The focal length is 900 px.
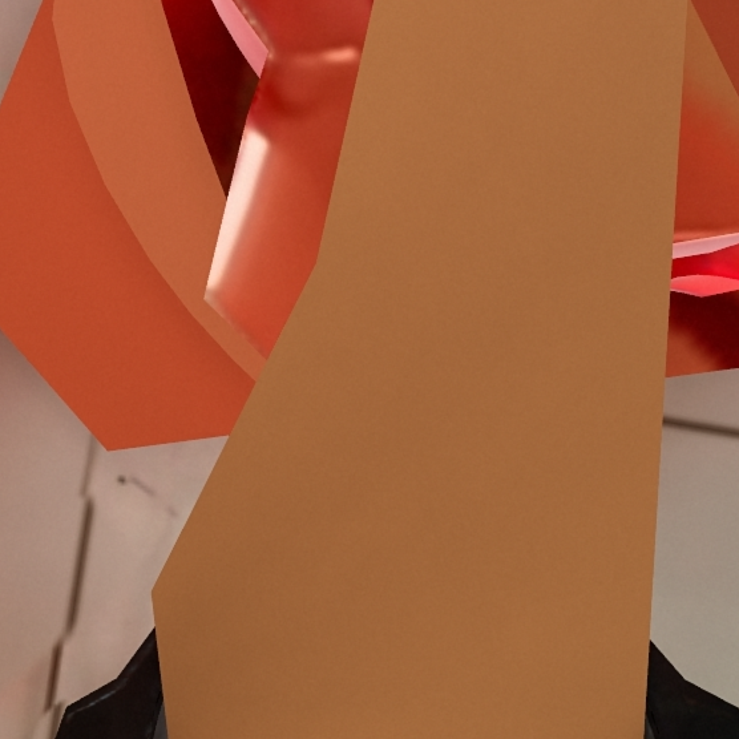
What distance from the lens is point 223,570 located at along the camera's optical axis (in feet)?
0.359

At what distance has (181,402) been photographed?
324mm

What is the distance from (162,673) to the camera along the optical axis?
10.9 cm

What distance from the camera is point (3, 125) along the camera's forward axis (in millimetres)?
323

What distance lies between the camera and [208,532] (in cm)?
10.9

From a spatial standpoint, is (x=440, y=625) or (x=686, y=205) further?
(x=686, y=205)

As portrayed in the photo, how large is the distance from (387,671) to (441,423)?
0.104 ft

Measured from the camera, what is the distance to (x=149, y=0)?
277 mm

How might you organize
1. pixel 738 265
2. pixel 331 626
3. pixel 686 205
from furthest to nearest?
1. pixel 738 265
2. pixel 686 205
3. pixel 331 626

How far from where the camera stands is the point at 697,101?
185 millimetres

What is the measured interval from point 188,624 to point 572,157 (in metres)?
0.074

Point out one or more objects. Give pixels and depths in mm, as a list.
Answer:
- angular block (517, 97): 110 mm

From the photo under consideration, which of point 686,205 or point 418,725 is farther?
point 686,205

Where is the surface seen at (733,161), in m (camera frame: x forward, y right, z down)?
(0.185, 0.074, -0.042)

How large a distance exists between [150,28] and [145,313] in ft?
0.315

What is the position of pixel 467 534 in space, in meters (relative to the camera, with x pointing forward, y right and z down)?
(0.110, 0.012, 0.020)

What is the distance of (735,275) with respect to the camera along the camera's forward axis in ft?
0.917

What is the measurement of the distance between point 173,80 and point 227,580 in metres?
0.207
